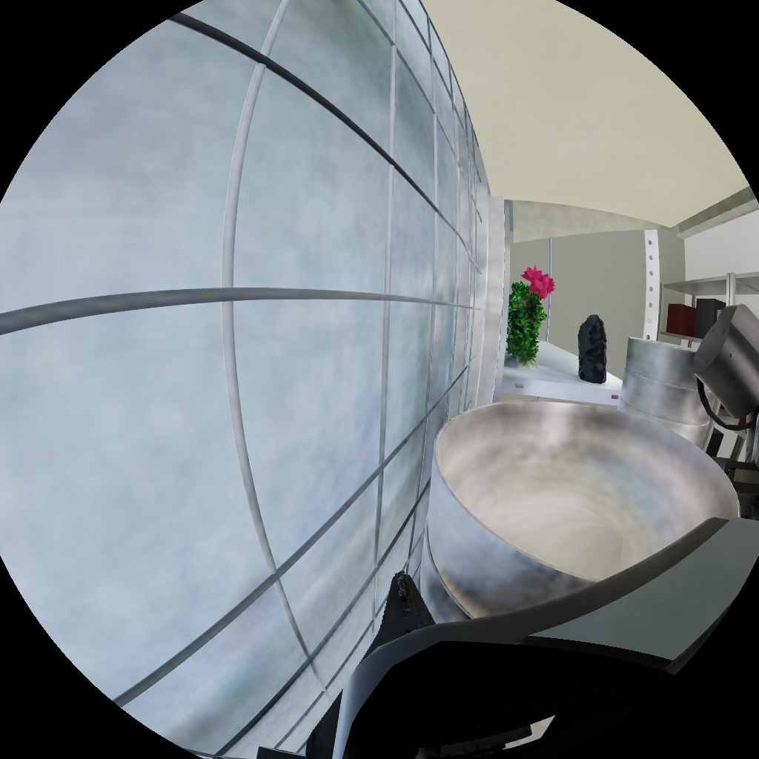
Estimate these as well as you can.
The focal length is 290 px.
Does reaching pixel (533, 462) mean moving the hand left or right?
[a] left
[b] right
b
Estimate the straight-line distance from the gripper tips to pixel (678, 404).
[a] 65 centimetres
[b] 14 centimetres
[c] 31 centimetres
c
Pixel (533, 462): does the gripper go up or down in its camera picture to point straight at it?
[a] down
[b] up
b
